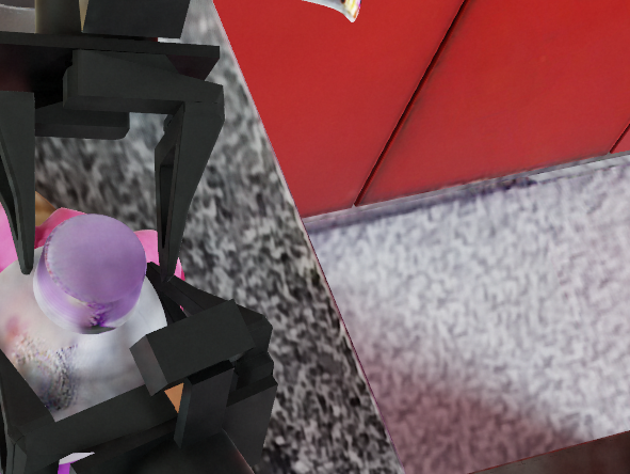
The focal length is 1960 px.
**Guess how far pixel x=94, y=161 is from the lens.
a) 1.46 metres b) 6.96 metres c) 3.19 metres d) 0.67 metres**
a

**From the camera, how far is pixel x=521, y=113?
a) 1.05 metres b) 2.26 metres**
b

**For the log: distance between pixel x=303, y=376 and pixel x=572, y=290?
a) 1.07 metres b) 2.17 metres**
a

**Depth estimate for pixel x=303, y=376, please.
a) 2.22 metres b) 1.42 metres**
b

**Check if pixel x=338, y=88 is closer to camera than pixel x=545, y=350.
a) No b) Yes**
b

